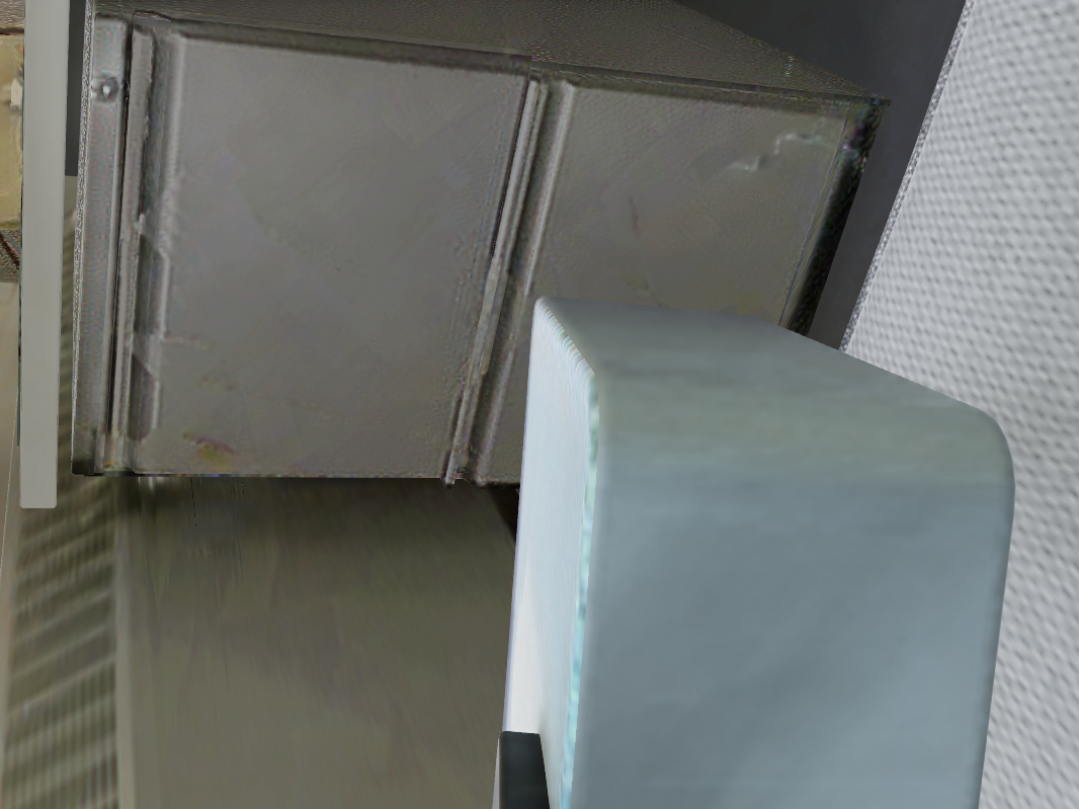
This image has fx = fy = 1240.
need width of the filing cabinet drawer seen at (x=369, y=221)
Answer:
around 0.31 metres
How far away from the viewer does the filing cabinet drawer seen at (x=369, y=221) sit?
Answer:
around 1.00 metres
